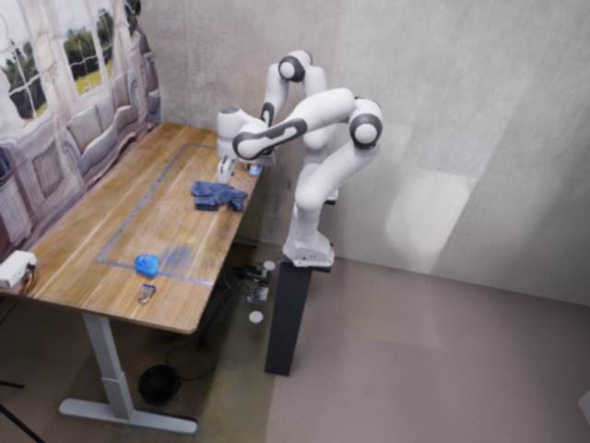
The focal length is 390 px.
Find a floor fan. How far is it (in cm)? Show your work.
Pixel: (170, 379)
Opposite edges: (159, 364), (159, 407)
Size in pixels = 407 - 364 = 43 px
Physical size ≈ 21.6 cm
Depth = focal length * physical size / size in pixels = 390 * 21.6 / 43 = 195.9 cm
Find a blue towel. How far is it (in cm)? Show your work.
Pixel: (208, 197)
Opposite edges: (192, 194), (243, 201)
Size in pixels = sqrt((243 - 192)^2 + (201 - 194)^2) = 51 px
Physical size ≈ 25.4 cm
Depth = focal length * physical size / size in pixels = 390 * 25.4 / 51 = 194.2 cm
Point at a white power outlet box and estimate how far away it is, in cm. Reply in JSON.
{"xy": [22, 262], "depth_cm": 138.6}
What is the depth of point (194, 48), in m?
2.207
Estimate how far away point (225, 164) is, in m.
1.377
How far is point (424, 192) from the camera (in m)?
2.546
